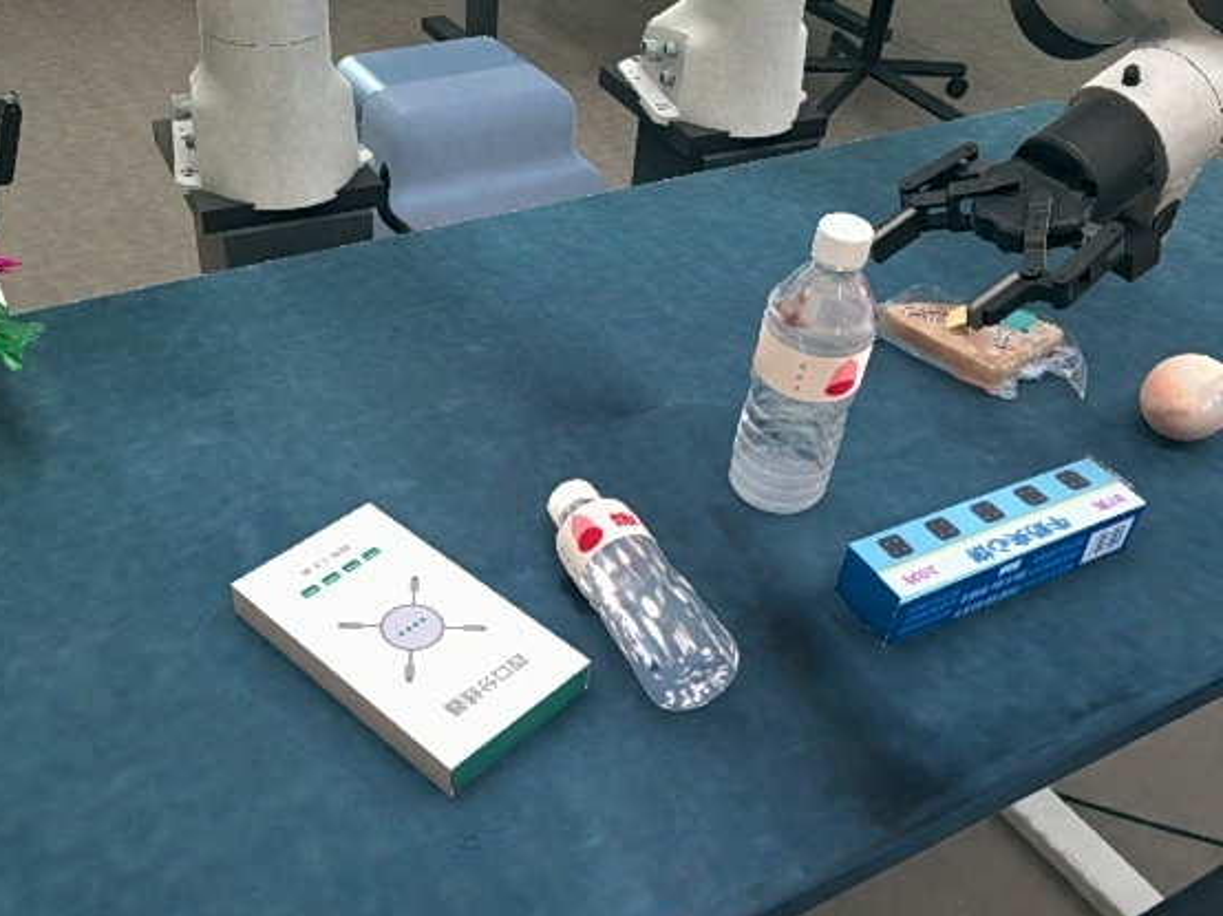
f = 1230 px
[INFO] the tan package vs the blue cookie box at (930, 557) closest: blue cookie box
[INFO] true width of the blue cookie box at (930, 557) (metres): 0.065
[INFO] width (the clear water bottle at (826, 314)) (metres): 0.067
